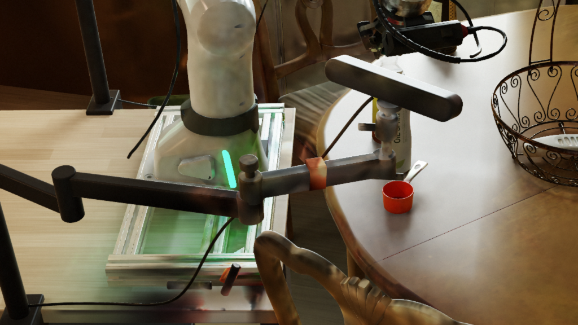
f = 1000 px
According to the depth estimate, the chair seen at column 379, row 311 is 1.32 meters from the camera.
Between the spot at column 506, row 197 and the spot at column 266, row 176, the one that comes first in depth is the spot at column 266, row 176.
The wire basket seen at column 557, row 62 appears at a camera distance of 1.89 meters.
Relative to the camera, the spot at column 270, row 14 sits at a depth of 3.20 meters.
